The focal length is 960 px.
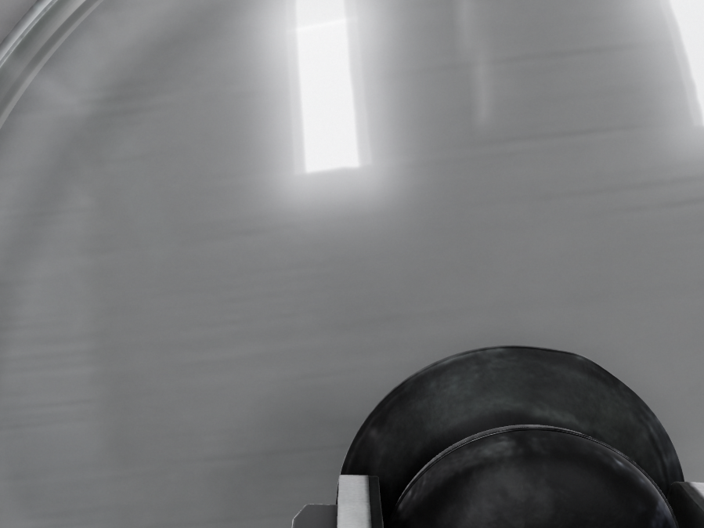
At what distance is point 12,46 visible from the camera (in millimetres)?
172

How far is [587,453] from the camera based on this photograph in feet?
0.47

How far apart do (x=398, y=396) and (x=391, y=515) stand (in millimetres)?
23

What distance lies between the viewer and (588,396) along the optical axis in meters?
0.16

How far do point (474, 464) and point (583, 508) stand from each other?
0.053ft

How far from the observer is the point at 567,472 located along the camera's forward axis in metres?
0.14

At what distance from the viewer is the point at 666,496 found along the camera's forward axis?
0.540 feet

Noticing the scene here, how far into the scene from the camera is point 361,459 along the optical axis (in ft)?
0.54

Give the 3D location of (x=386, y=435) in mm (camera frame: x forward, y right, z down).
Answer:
(163, 6, 29)

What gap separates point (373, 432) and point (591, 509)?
0.130 ft

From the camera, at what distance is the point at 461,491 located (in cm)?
14.1

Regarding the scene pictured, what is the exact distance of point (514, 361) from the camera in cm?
16.1

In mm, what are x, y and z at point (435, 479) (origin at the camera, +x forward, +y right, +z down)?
(143, 12, 32)

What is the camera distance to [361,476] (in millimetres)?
156

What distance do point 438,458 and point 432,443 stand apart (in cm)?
1.4

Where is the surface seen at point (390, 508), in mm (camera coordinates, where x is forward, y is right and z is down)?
(162, 6, 41)
